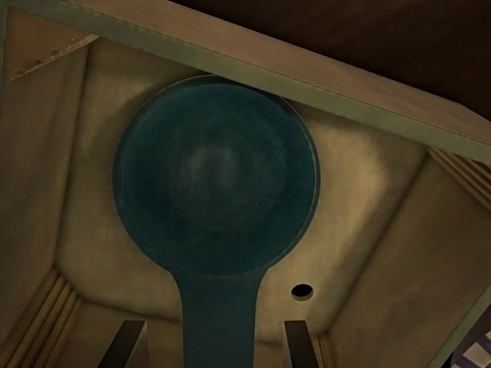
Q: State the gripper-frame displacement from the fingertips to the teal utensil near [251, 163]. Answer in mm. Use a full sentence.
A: In the end effector's own frame, reaching the teal utensil near [251, 163] takes a move of 12 mm to the right, 57 mm up and 22 mm forward.
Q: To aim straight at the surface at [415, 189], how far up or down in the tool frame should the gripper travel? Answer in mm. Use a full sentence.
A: Relative to where the jaws point in the wrist view, the surface at [415, 189] is 46 mm up.
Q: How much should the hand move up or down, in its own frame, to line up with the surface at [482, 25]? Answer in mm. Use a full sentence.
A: The tool-frame vertical offset from the gripper line to the surface at [482, 25] comes out to 103 mm up.
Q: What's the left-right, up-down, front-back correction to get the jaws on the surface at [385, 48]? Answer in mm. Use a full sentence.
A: Using the gripper's own axes, the move from the fingertips to the surface at [385, 48] is 57 mm to the right, 96 mm up and 22 mm forward.
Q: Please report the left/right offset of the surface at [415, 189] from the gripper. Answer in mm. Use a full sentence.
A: The off-center distance of the surface at [415, 189] from the gripper centerline is 73 mm to the right.
